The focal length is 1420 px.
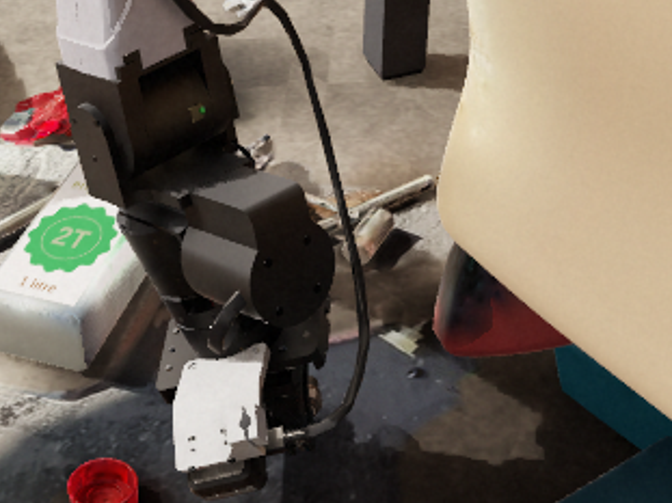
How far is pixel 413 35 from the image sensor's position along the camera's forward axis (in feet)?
4.022

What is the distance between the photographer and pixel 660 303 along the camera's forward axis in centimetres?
60.5

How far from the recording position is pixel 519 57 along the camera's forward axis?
62.5 centimetres

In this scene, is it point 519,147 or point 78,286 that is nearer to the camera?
point 519,147

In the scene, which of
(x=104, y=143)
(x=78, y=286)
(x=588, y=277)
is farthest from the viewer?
(x=78, y=286)

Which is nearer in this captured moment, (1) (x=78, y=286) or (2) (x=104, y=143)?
(2) (x=104, y=143)

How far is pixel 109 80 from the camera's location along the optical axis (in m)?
0.702

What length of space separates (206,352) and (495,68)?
0.261 meters

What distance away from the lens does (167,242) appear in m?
0.756

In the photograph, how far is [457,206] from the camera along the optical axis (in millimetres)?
688

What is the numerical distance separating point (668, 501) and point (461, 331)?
159mm

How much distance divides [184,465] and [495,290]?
0.198 metres

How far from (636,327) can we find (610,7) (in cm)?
13.8

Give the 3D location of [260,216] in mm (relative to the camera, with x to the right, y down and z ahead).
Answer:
(-37, -17, 694)

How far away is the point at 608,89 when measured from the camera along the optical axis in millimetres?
589

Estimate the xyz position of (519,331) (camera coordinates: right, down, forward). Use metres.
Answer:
(0.101, 0.044, 0.796)

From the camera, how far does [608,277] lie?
624 mm
